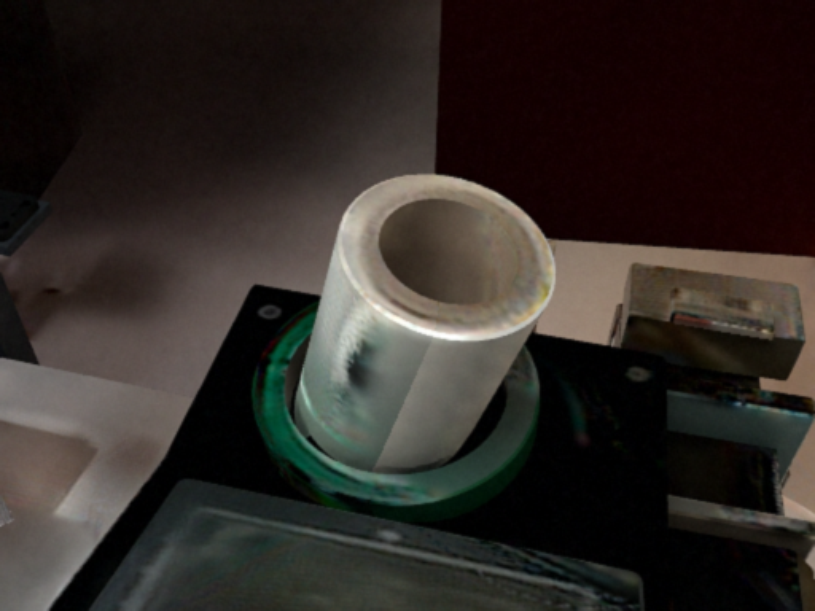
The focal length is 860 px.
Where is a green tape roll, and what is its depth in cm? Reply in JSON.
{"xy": [276, 381], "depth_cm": 28.3}
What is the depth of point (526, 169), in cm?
208.6
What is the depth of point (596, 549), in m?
0.256
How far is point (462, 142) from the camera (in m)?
2.050
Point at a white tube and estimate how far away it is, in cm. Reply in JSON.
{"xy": [422, 333], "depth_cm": 21.1}
